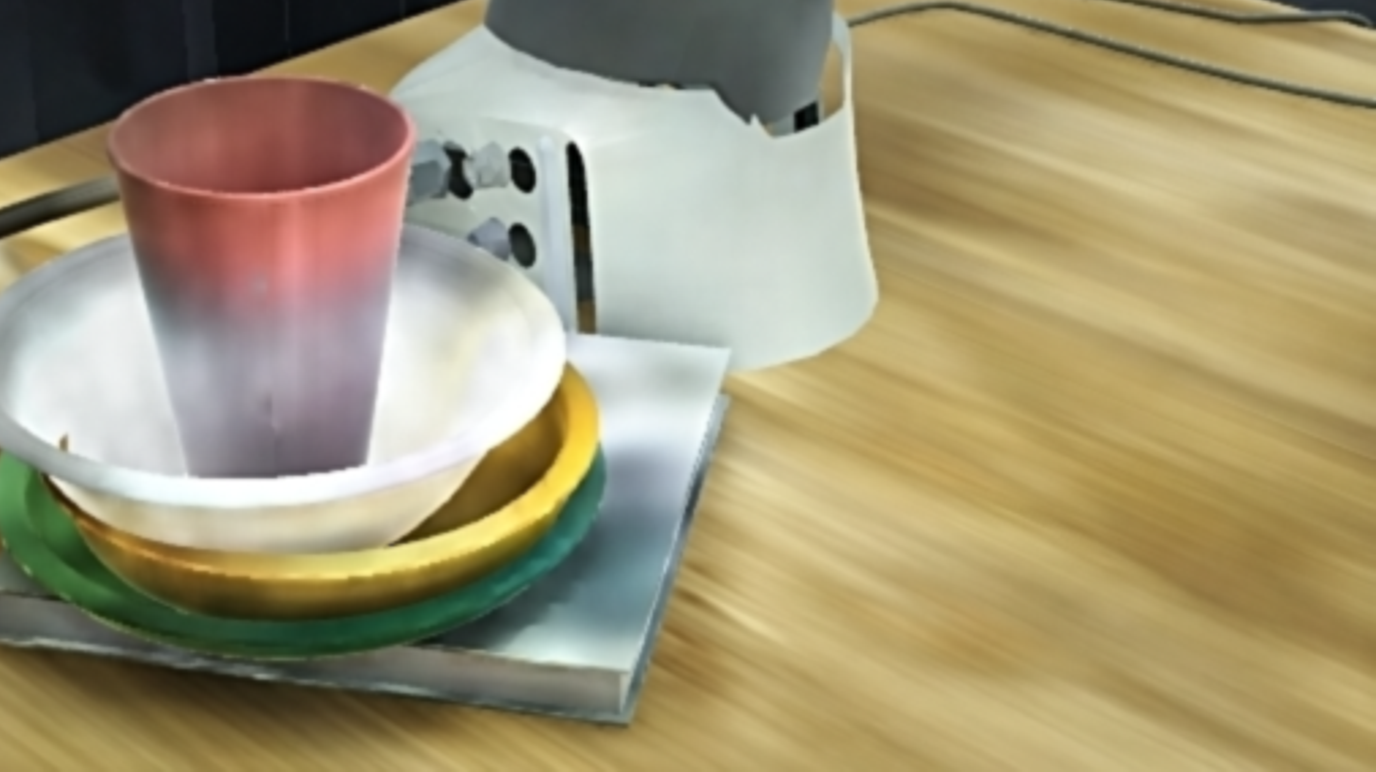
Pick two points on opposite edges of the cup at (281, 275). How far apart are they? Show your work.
Real size ≈ 7.2 cm
Endpoints: (139, 275), (394, 275)
Size in the image = 394 - 139 = 255 px
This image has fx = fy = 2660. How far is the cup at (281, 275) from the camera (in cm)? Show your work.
Distance = focal length · real size / size in the image = 2660 · 7.2 / 255 = 75.1 cm
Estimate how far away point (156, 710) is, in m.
0.771
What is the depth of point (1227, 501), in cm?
87.5
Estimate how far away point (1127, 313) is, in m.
0.996
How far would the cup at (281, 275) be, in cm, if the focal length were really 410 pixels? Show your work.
Distance = focal length · real size / size in the image = 410 · 7.2 / 255 = 11.6 cm
